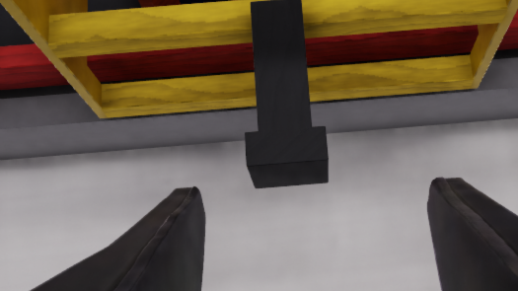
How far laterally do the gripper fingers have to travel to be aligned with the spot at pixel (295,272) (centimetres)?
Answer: Left 0.6 cm.
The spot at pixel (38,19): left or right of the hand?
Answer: Left.
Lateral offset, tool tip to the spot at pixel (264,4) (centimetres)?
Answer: Left 1.1 cm.
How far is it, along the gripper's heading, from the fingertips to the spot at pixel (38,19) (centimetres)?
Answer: About 4.7 cm.
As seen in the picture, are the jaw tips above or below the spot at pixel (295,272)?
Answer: Above.
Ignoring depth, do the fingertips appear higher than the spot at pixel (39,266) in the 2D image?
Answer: Yes.
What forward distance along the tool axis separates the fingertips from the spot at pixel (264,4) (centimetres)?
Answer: About 4.8 cm.
